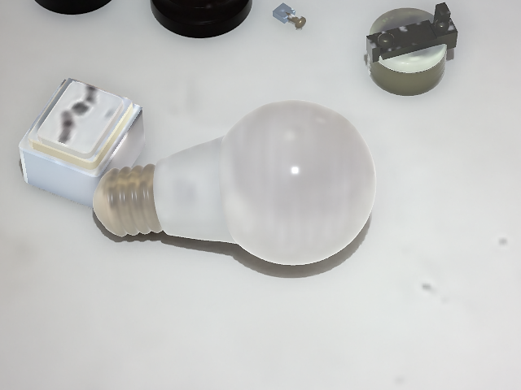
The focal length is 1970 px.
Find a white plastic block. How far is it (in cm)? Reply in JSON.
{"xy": [108, 133], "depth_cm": 74.4}
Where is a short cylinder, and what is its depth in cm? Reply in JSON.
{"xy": [399, 68], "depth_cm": 77.6}
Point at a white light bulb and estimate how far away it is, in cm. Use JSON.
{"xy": [304, 202], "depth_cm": 69.5}
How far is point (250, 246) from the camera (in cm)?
71.2
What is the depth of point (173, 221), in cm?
72.3
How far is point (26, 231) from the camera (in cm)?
75.0
